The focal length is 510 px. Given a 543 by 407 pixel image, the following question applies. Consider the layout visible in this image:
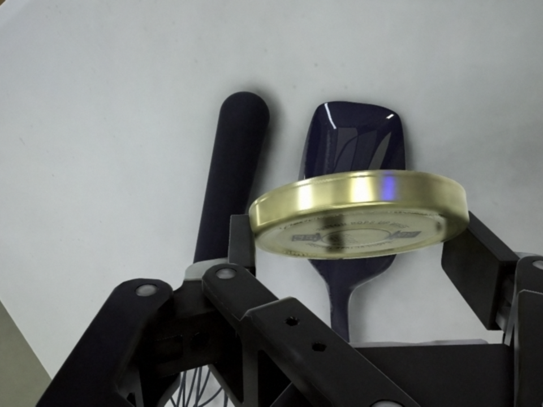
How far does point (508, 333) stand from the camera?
0.12 m

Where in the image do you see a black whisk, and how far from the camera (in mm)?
(245,137), 233 mm

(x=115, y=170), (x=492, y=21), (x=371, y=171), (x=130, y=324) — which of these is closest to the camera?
(x=130, y=324)

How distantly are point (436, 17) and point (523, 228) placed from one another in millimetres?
92

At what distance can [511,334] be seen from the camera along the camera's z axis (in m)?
0.11

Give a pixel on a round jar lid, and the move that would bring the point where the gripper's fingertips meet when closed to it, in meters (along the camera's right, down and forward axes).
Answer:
(410, 216), offset (0.012, -0.005, -0.035)

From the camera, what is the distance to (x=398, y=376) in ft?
0.30

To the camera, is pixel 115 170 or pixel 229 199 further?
pixel 115 170

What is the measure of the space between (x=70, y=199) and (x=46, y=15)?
0.13 m

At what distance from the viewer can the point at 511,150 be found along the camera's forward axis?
199 mm

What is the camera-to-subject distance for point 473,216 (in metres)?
0.16

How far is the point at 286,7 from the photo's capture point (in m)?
0.22

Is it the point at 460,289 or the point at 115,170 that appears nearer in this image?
the point at 460,289

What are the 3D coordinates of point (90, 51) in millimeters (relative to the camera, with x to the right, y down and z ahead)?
(-103, -86, 287)

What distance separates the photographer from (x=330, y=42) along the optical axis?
21.5 centimetres

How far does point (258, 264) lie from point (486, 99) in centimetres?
15.5

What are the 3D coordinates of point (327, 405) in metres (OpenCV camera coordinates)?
(0.009, 0.031, 0.078)

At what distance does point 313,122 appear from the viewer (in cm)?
23.0

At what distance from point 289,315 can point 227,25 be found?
0.572 feet
